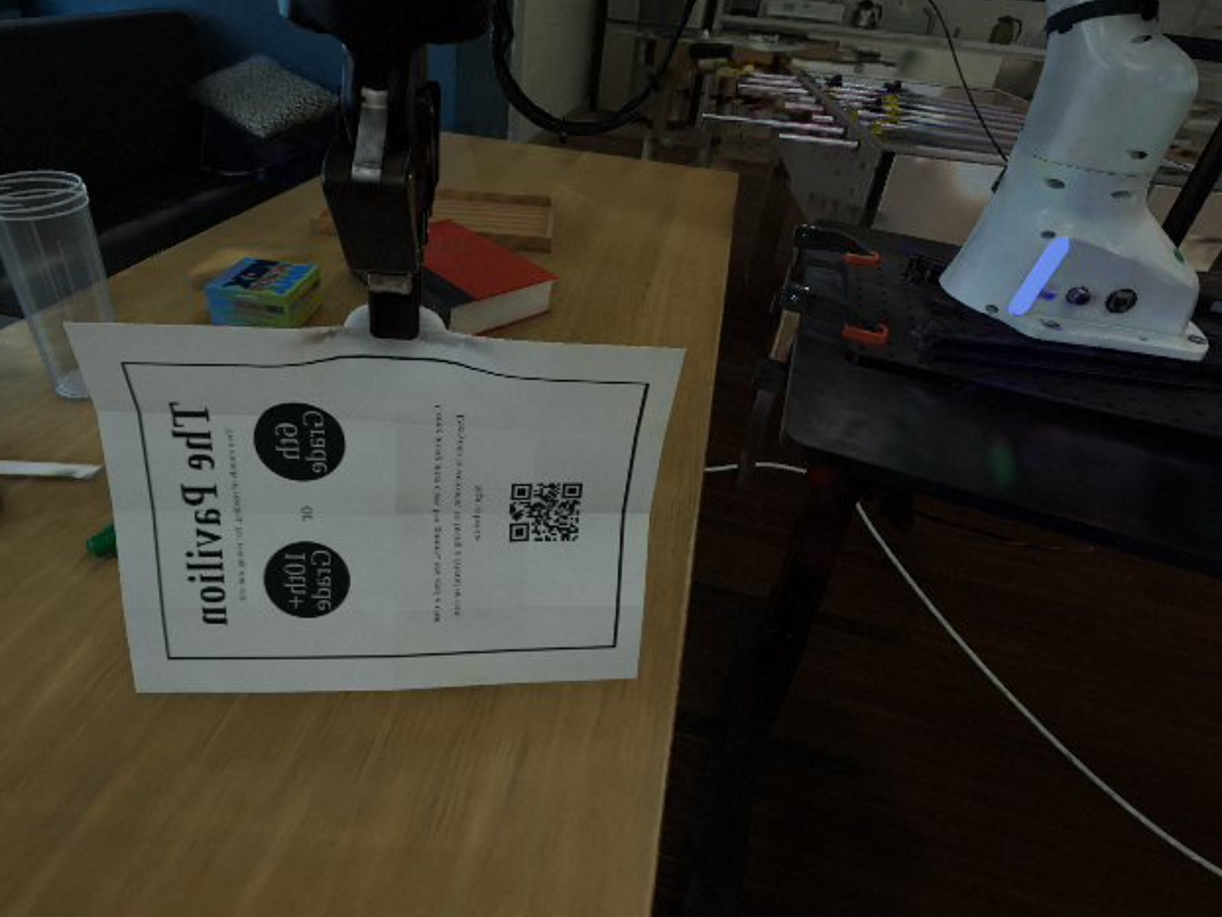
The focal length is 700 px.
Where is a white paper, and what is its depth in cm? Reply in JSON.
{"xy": [233, 506], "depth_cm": 35.9}
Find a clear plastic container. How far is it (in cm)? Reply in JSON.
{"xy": [20, 213], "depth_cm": 56.1}
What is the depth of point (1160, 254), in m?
0.60
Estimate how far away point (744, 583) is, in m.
1.51
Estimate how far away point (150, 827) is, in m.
0.36
